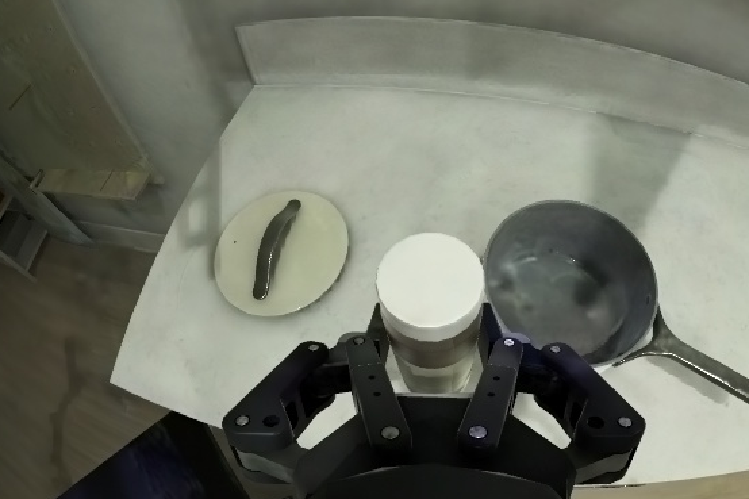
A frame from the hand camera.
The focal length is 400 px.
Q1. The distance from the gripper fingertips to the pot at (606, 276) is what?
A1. about 0.374 meters

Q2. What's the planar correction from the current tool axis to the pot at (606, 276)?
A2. 0.232 meters right, 0.097 meters down

